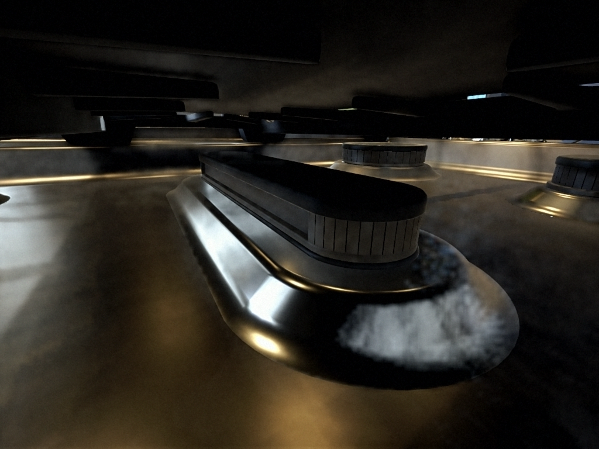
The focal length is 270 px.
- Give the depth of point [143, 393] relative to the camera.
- Approx. 61 millimeters.
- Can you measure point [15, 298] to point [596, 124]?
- Approx. 237 millimeters.
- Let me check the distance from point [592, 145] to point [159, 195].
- Approx. 461 millimeters.
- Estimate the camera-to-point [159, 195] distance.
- Approx. 245 millimeters.
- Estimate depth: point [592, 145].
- Approx. 307 millimeters.
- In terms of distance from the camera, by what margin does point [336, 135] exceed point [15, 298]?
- Approx. 434 millimeters.
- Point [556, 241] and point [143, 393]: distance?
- Approx. 200 millimeters.
